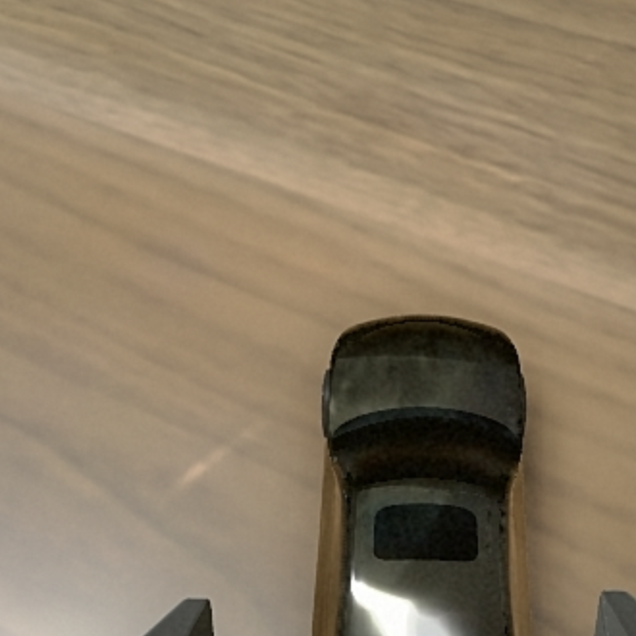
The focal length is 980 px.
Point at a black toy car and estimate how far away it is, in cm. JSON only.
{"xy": [399, 421], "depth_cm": 13.4}
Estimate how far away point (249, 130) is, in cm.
18.1
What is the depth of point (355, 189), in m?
0.174
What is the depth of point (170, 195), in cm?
17.3
